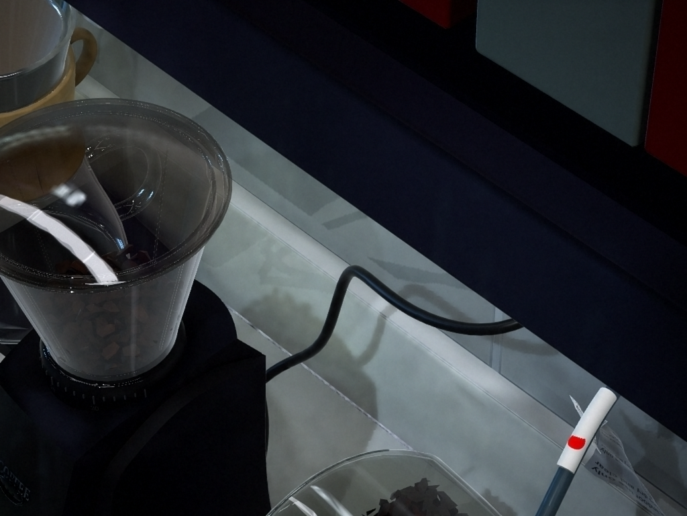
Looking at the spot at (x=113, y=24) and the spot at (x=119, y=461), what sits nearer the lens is the spot at (x=113, y=24).
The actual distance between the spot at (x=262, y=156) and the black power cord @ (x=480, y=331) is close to 311 mm.
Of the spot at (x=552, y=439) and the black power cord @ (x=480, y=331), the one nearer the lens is the black power cord @ (x=480, y=331).
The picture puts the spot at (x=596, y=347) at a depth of 491 mm.
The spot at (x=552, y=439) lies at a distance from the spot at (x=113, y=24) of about 610 mm.
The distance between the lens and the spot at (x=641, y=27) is 466 mm.
